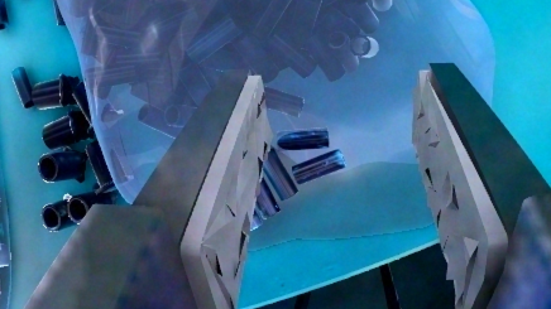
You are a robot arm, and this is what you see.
Prompt: Which way is the loose cap seen at (43, 96), left or right of the gripper jaws?
Response: The loose cap seen at (43, 96) is positioned to the gripper's left.

Prompt: In 3D, how far are the fingertips from the dark cylinder seen at (335, 164)?
Response: The gap from the gripper tips to the dark cylinder seen at (335, 164) is around 17.6 cm.

Prompt: Would moving the gripper 30 cm in its pointing direction leave it still before the loose cap seen at (43, 96)?
Response: no

